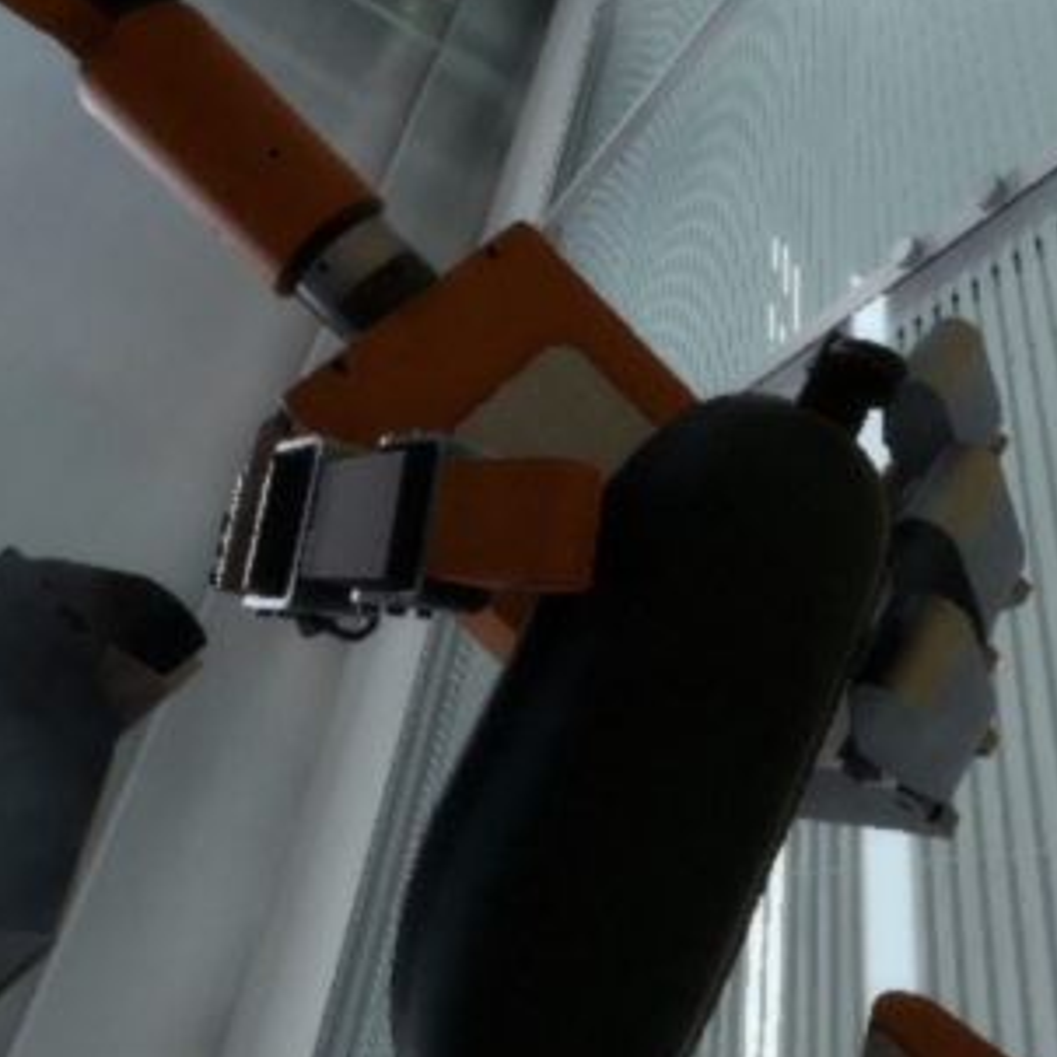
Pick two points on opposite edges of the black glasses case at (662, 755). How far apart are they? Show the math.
Real span ≈ 7.2 cm
Edges: (490, 687), (797, 810)
Span in pixels = √((797 − 490)² + (810 − 687)²) = 331 px
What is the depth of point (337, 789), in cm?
181.4
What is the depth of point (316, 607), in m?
0.206
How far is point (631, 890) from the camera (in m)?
0.159
